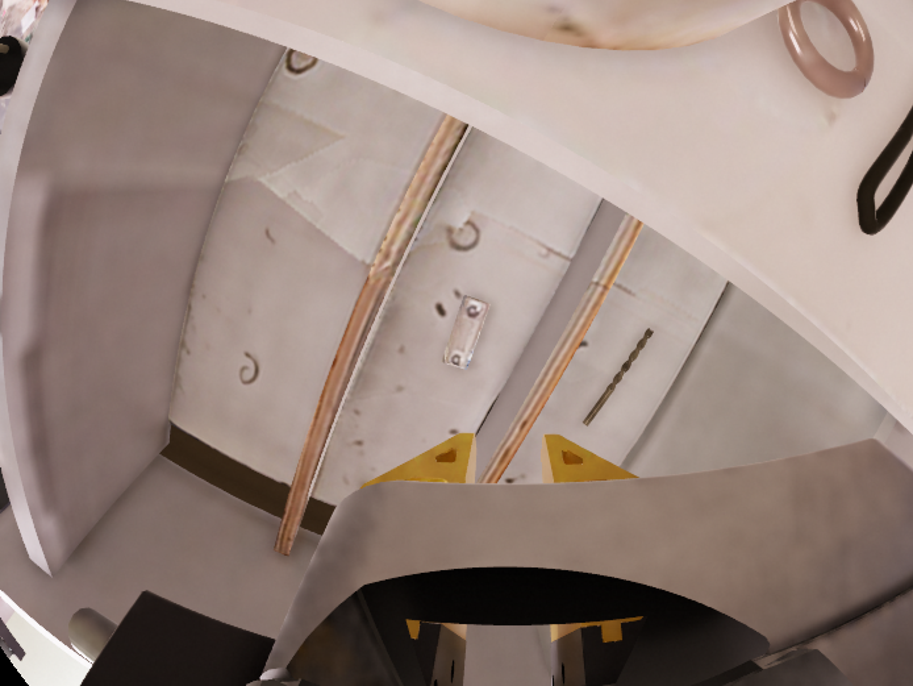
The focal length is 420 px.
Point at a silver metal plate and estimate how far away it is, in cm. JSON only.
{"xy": [454, 352], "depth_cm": 25.7}
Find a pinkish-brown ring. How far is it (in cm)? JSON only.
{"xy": [826, 74], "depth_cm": 4.7}
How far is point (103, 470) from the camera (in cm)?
16.0
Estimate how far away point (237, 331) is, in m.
0.240
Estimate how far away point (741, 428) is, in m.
0.213
